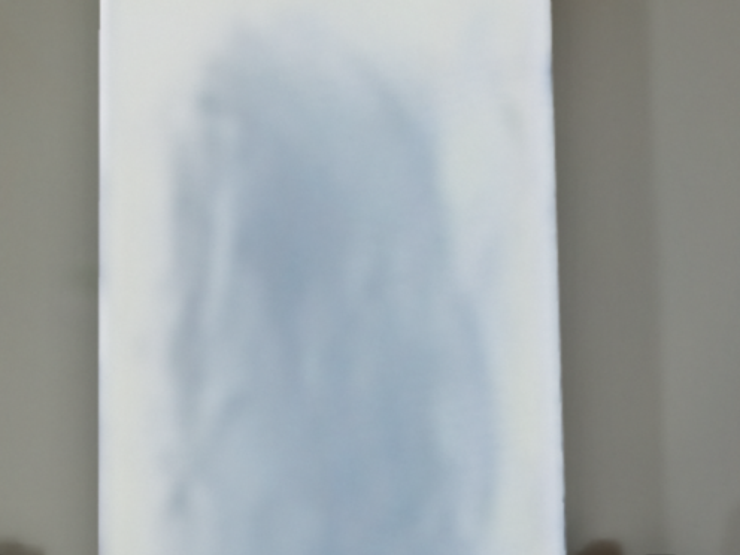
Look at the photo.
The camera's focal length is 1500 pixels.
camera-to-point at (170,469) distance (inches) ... 7.4
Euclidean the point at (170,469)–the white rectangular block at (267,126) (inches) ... 1.8
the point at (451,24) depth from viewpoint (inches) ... 7.7
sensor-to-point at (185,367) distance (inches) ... 7.4
